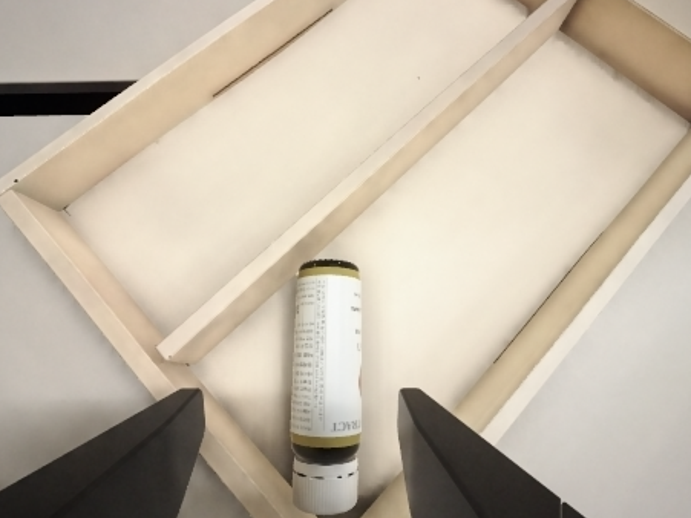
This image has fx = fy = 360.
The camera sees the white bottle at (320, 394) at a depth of 12 centimeters.
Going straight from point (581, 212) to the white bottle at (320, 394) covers 14 centimeters.
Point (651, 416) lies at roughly 15 centimeters from the camera.
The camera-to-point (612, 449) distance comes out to 14 centimeters.
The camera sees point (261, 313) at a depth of 15 centimeters.
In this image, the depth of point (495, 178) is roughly 17 centimeters.
